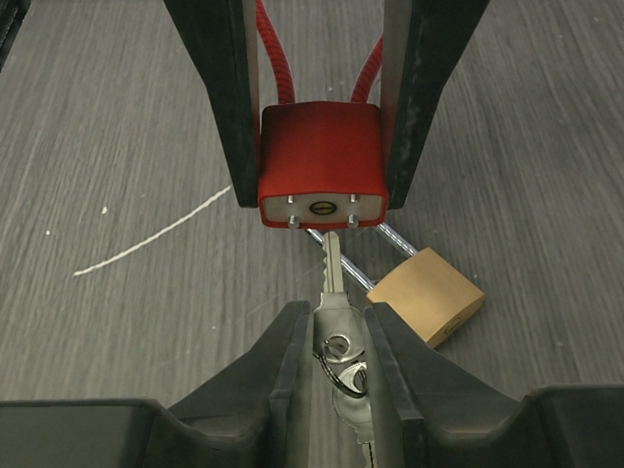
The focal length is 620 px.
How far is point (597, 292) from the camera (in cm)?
21.2
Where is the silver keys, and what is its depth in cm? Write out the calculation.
Location: (347, 403)
Opposite edges: (327, 232), (346, 424)
Span in the image = sqrt((346 - 327)**2 + (424 - 232)**2) = 193 px
Real span ~ 4.7 cm
Depth = focal length * real span / span in the image = 620 * 4.7 / 193 = 15.1 cm
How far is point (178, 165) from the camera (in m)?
0.26
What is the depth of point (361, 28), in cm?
30.9
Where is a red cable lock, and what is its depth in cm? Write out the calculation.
Location: (331, 163)
Opposite edges: (261, 115), (380, 114)
Span in the image = sqrt((380 - 261)**2 + (115 - 114)**2) = 119 px
Real span ~ 3.3 cm
Depth = focal length * real span / span in the image = 620 * 3.3 / 119 = 17.2 cm
